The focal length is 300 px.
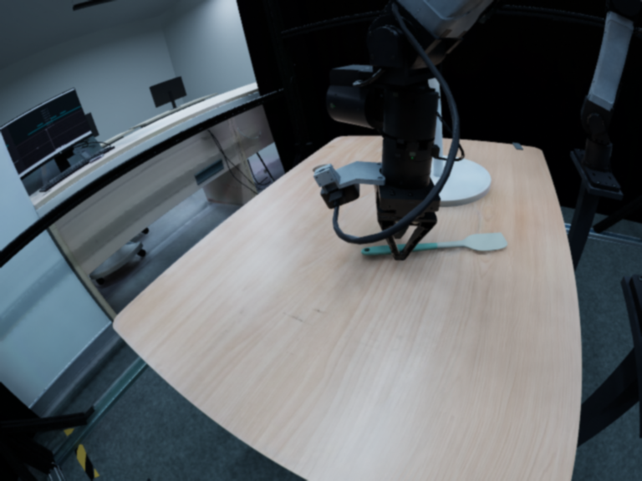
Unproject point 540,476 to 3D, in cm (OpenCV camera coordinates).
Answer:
(17.0, 18.3, 13.6)

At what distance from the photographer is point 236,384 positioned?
276mm

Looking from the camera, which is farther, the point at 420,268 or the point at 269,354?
the point at 420,268

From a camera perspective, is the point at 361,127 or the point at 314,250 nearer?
the point at 314,250

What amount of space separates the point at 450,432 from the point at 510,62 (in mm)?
1642

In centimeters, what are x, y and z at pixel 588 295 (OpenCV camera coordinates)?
(107.2, 22.0, 85.6)

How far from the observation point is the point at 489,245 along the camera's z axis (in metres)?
0.361

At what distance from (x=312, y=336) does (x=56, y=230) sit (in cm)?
123.8

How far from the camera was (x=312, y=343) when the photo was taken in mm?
304

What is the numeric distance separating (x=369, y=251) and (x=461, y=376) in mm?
205

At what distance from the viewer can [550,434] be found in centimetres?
16.0

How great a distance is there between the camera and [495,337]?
25.6cm

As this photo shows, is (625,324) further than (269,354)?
Yes

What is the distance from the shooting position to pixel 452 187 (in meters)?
0.489

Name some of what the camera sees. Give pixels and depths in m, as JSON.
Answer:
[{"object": "teal spatula", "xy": [479, 240], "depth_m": 0.373}]

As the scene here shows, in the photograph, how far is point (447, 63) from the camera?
130.6cm

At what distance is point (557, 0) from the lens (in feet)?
2.481

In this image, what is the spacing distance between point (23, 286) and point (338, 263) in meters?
1.312
